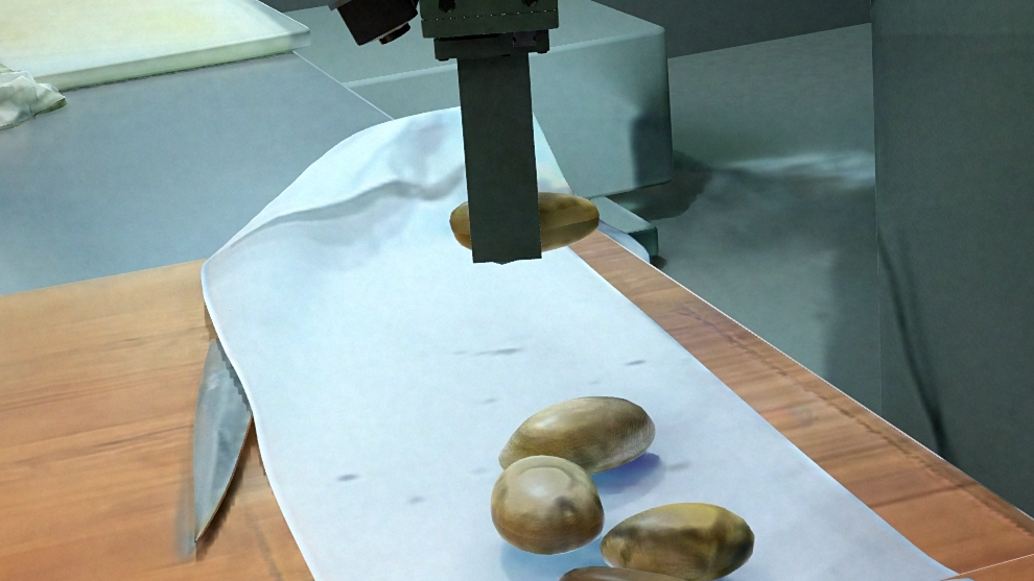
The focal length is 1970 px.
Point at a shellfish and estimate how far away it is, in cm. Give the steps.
Position in the image: (542, 512)
Endpoints: (490, 505), (602, 505)
Span in pixels = 602 − 490 = 112 px
Actual span ≈ 4.0 cm
Distance from the camera = focal length × actual span / span in pixels = 1970 × 4.0 / 112 = 70.4 cm
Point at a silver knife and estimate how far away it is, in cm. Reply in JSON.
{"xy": [225, 388], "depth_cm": 85.7}
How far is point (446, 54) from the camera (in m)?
0.64
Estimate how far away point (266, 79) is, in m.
1.63
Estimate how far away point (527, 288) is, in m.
0.97
